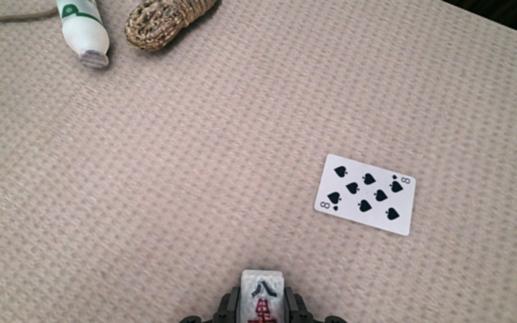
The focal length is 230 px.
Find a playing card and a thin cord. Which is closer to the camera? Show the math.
Playing card: pixel (386, 213), depth: about 20.8 cm
Thin cord: pixel (23, 16), depth: about 25.5 cm
Compare the depths: 20.8 < 25.5
Closer: playing card
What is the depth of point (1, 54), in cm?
24.9
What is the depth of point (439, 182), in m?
0.220
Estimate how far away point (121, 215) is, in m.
0.209
